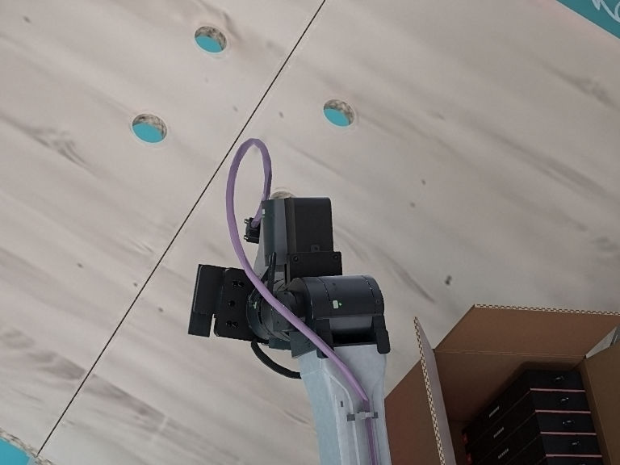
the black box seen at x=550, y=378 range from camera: 1.66 meters
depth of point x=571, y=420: 1.62 meters
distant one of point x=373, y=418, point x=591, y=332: Point x=591, y=332
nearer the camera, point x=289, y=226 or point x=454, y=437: Point x=289, y=226
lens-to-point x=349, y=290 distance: 1.15 meters
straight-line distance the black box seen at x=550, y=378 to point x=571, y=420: 0.06 meters
